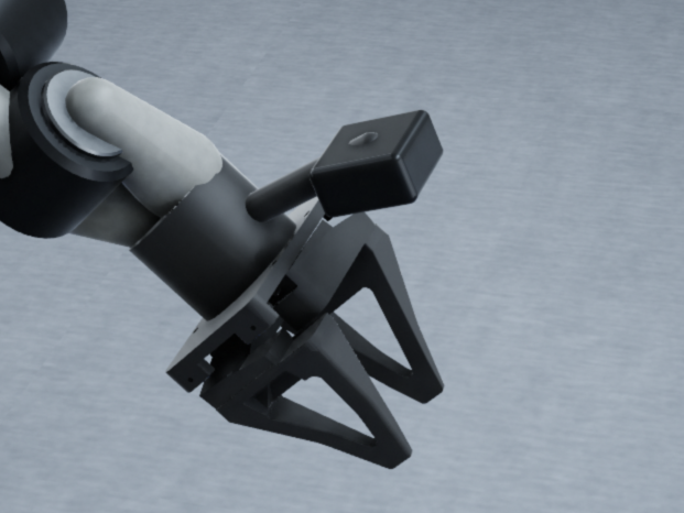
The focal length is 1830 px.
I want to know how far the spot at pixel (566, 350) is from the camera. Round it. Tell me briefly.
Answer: Roughly 2.3 m from the viewpoint.
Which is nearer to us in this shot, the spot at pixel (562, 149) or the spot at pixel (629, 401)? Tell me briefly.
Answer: the spot at pixel (629, 401)
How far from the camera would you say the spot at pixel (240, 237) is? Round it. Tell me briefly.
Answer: About 0.8 m.
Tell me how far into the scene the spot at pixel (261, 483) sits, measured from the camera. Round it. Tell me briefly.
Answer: That's 2.1 m.
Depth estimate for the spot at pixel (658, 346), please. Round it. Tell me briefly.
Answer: 2.3 m from the camera.
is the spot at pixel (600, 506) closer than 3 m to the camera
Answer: yes
